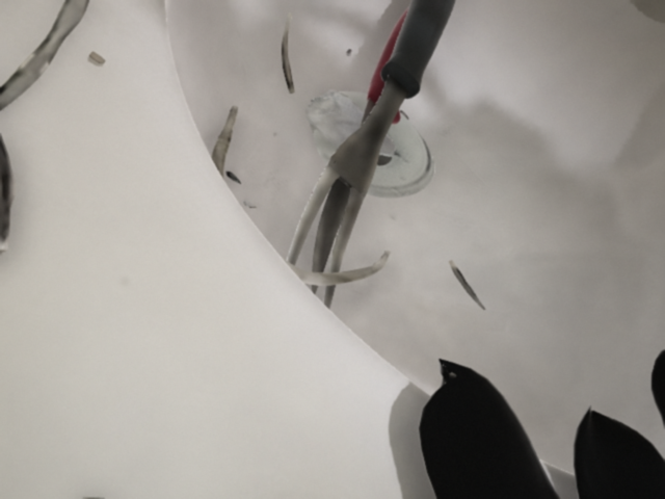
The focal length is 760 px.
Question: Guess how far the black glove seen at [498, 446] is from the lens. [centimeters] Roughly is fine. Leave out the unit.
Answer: 14

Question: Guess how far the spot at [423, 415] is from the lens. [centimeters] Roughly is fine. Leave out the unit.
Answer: 15

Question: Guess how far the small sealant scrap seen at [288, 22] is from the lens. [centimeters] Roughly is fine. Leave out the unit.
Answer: 34

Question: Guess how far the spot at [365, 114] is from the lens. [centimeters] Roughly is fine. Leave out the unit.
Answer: 31

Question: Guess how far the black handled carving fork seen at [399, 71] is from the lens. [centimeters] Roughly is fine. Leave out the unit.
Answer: 31

